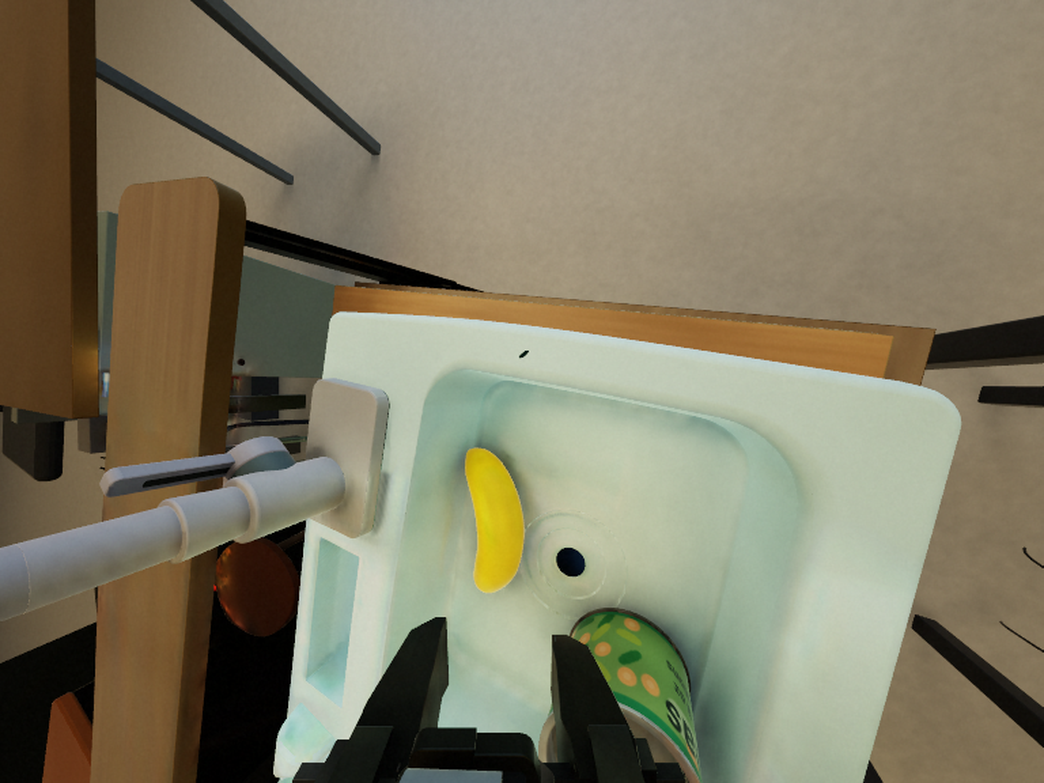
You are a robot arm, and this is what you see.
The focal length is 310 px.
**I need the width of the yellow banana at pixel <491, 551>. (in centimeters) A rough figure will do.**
about 3 centimeters

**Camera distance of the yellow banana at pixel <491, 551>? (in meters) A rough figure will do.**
about 0.18 meters

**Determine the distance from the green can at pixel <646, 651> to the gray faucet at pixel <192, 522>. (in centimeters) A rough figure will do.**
about 20 centimeters

